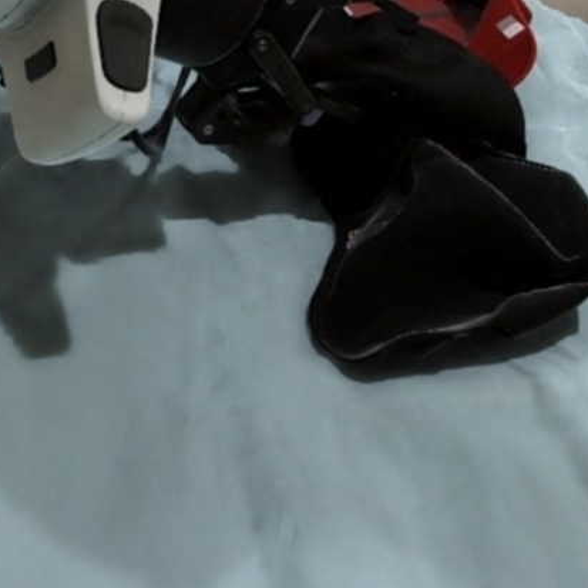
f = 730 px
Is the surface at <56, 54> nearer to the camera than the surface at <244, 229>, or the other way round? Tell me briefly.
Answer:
The nearer one is the surface at <56, 54>.
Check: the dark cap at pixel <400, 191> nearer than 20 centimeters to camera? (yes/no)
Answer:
No.
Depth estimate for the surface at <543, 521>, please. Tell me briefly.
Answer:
Looks like 30.2 centimeters.
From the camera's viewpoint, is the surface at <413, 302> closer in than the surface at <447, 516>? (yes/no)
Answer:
No.
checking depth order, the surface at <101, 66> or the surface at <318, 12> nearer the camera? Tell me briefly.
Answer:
The surface at <101, 66>, it seems.
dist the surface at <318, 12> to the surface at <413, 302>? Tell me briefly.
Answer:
I get 15.6 centimeters.
